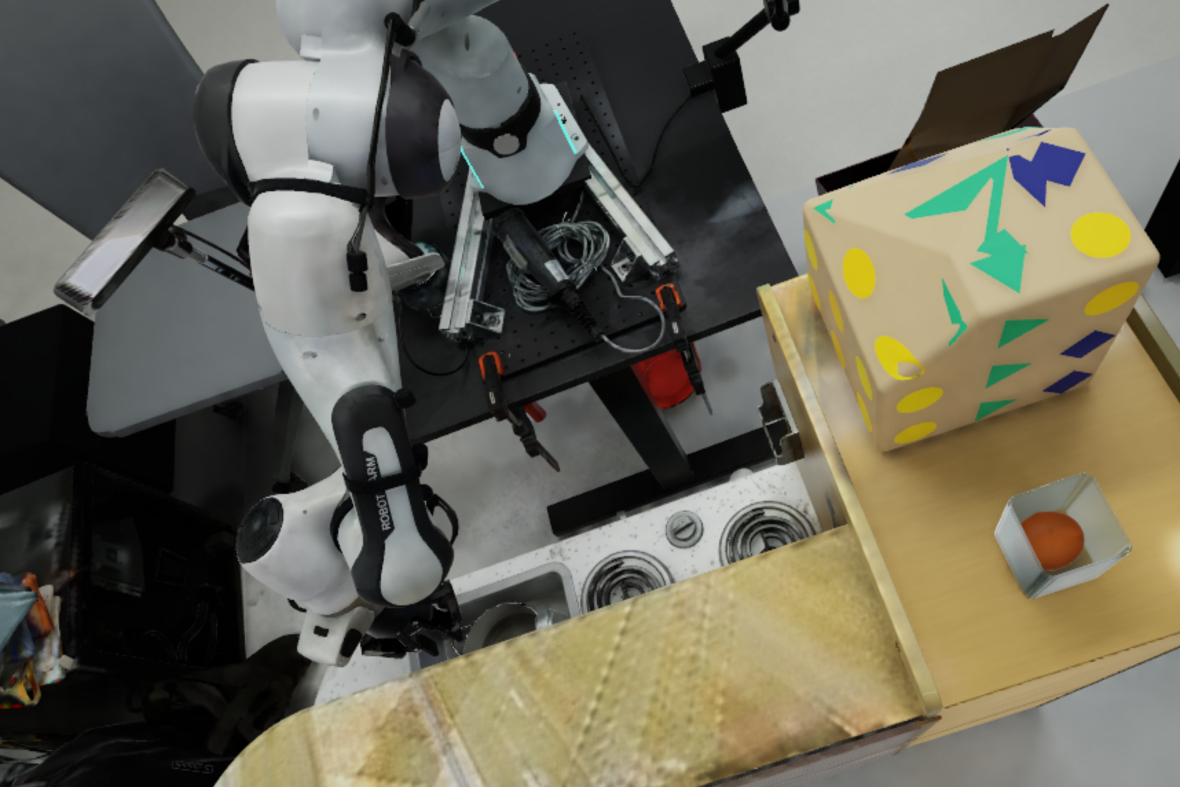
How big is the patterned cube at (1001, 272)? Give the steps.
Physical size ≈ 22.5 cm
Opposite edges: (828, 331), (1141, 226)
Apparent size = √((1141 - 828)² + (331 - 226)²) = 330 px
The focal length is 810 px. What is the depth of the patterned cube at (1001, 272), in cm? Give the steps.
Depth = focal length · physical size / apparent size = 810 · 22.5 / 330 = 55.2 cm
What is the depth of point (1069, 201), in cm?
52.0
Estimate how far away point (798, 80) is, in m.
2.175
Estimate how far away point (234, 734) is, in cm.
161.7
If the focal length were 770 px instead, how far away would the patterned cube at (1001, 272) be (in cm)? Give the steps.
Depth = focal length · physical size / apparent size = 770 · 22.5 / 330 = 52.5 cm
